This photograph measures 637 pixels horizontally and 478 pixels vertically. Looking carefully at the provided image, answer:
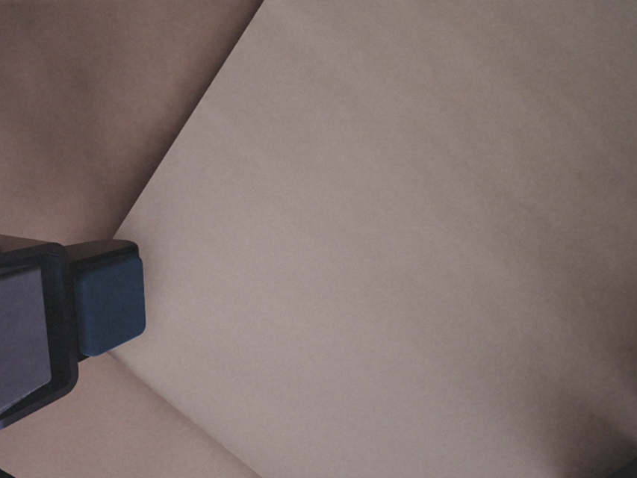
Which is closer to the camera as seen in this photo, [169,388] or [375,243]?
[375,243]

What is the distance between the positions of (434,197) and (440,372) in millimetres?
48

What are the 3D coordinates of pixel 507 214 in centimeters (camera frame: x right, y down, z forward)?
(4.7, -0.6, 12.3)

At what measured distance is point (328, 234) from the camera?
0.436 feet

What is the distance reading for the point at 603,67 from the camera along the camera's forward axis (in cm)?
11.2

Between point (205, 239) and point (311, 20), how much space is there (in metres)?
0.065

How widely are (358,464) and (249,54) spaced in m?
0.119

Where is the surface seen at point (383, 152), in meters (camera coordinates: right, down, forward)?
(0.017, -0.022, 0.126)

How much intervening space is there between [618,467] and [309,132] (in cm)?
12.1

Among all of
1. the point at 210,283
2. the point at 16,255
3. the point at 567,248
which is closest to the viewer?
the point at 16,255

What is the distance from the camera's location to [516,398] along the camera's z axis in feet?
0.431

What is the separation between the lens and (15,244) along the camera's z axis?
10.3 centimetres

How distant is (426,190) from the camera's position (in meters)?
0.126

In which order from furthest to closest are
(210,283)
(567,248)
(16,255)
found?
(210,283), (567,248), (16,255)

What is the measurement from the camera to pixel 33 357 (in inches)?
4.12

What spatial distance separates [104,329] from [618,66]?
13.4cm

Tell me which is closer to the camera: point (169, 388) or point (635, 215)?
point (635, 215)

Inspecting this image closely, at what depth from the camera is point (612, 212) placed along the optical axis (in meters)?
0.118

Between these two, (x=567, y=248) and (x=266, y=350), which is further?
(x=266, y=350)

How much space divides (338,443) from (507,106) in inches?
4.07

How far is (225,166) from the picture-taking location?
0.135 m

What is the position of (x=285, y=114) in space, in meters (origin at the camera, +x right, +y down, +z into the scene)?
(-0.008, -0.032, 0.129)

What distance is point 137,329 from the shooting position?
12.7 cm
